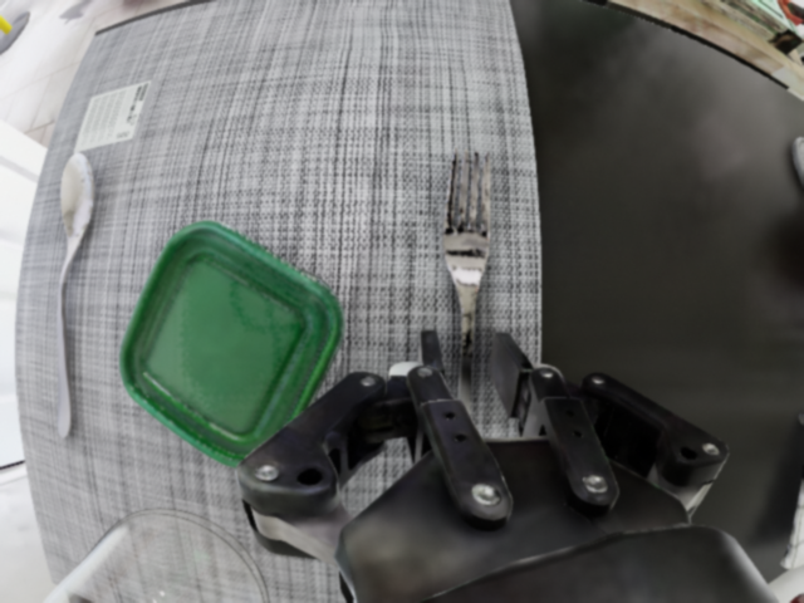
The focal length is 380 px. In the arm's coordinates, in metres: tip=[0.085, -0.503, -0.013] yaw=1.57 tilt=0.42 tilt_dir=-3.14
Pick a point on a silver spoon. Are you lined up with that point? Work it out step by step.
Silver spoon: pixel (76, 179)
Going straight down, the gripper lands at: (459, 350)
Error right in the image ≈ -0.236 m
Error up in the image ≈ 0.090 m
Image right, in the arm's axes = (cos(yaw), sin(yaw)) = (cos(1.57), sin(1.57)) = (0.001, 1.000)
Image up, in the arm's axes = (-sin(yaw), cos(yaw)) = (-1.000, 0.001)
Move = error right * image right + error up * image up = -0.236 * (0.001, 1.000) + 0.090 * (-1.000, 0.001) = (-0.090, -0.236) m
Target = tip + move = (0.085, -0.503) + (-0.090, -0.236) = (-0.005, -0.739) m
Distance to move = sqrt((-0.090)^2 + (-0.236)^2) = 0.253 m
Lined up (within 0.02 m)? 0.253 >= 0.02, so no
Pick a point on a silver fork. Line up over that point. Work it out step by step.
Silver fork: pixel (456, 245)
Going straight down, the gripper lands at: (459, 350)
Error right in the image ≈ -0.004 m
Error up in the image ≈ 0.050 m
Image right, in the arm's axes = (cos(yaw), sin(yaw)) = (cos(1.57), sin(1.57)) = (0.001, 1.000)
Image up, in the arm's axes = (-sin(yaw), cos(yaw)) = (-1.000, 0.001)
Move = error right * image right + error up * image up = -0.004 * (0.001, 1.000) + 0.050 * (-1.000, 0.001) = (-0.050, -0.004) m
Target = tip + move = (0.085, -0.503) + (-0.050, -0.004) = (0.035, -0.507) m
Distance to move = sqrt((-0.050)^2 + (-0.004)^2) = 0.050 m
Already lined up (within 0.02 m)? 0.050 >= 0.02, so no
